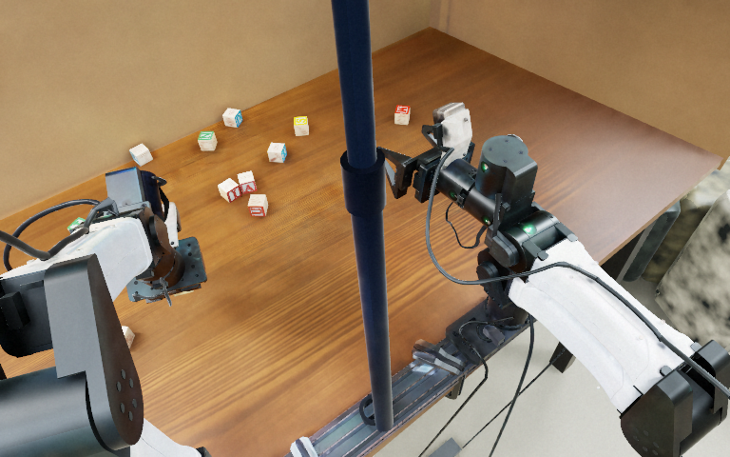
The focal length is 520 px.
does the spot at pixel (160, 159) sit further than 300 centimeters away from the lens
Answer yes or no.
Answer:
no
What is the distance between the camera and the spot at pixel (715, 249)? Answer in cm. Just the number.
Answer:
138
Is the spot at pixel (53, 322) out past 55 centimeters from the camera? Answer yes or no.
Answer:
no
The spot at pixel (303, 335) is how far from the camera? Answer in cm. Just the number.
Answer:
82
